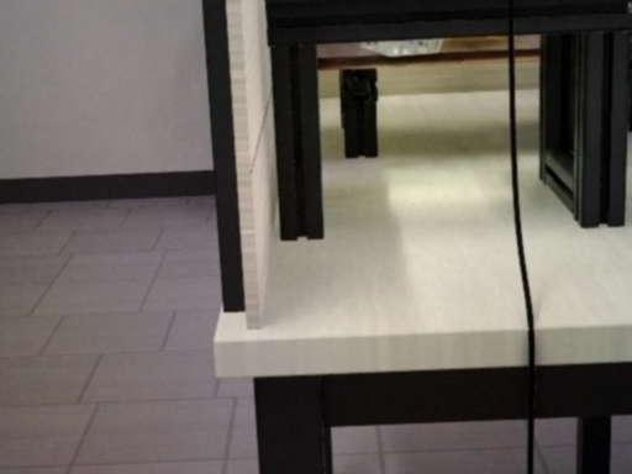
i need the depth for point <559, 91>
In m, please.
1.20 m.
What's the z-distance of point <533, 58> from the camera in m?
1.30 m.
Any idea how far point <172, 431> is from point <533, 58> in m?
1.38 m.
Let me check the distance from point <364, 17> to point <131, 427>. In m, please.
1.61 m.
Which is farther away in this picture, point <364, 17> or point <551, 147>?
Point <551, 147>.
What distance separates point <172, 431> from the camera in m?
2.42 m.
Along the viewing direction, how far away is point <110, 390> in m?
2.64 m.
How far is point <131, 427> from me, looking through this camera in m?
2.44 m.
